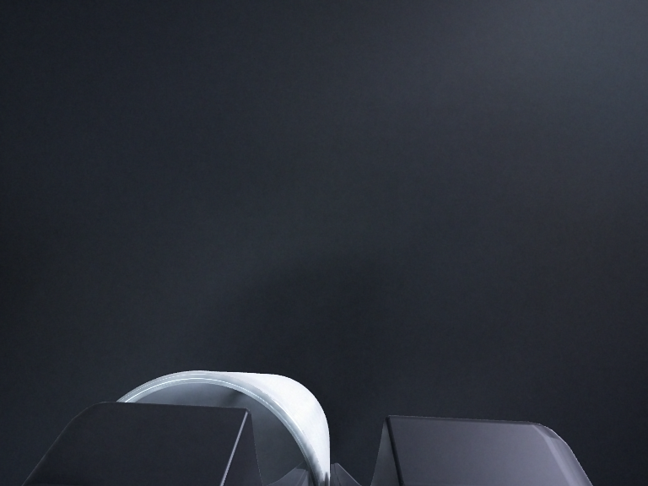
Q1. Is pixel column 256, row 304 or pixel column 130, row 418 the nearer one?
A1. pixel column 130, row 418

Q2. Tell me the distance between the camera and pixel column 18, row 425. I need it in cm. Round it. Digits only.
A2. 26

Q3. How far off is pixel column 389, row 258 from whoever took this picture (cm)? Round it. Digits only.
A3. 27

Q4. the depth at pixel column 101, row 379 (cm)? Round it. Digits only.
A4. 26

Q5. What's the depth of pixel column 10, row 255 in this frame (cm)? Round it. Digits only.
A5. 29

Q6. Please report the distance between the lens and pixel column 300, row 90. I need it in cm. Round it. Digits only.
A6. 30

Q7. In three-dimensional space, how far apart are pixel column 256, row 304 and pixel column 18, row 425 (cm)? Round it. Digits only.
A7. 16

